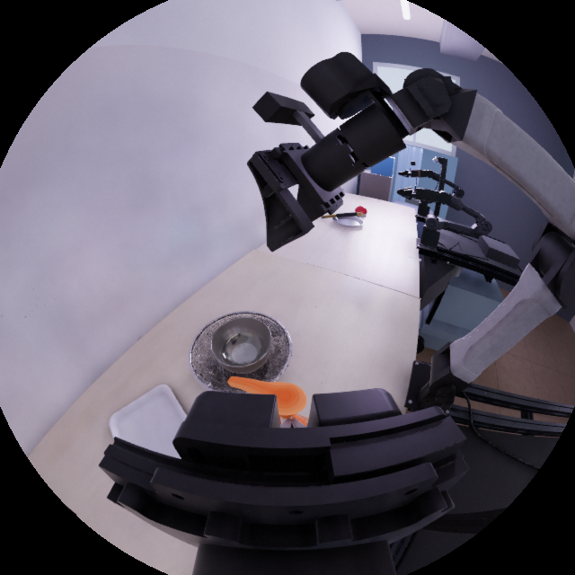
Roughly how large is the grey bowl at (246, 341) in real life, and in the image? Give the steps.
Real size ≈ 13.4 cm
Edge pixels: (210, 345), (271, 345)
Size in the image = 271 - 210 = 61 px
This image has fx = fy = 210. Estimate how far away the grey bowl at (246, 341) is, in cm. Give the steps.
Distance = focal length * real size / size in the image = 210 * 13.4 / 61 = 46.1 cm
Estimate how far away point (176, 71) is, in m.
0.297
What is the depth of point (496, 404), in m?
0.295
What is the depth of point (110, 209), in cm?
34.7
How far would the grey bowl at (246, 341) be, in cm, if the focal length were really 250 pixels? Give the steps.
Distance = focal length * real size / size in the image = 250 * 13.4 / 61 = 54.9 cm
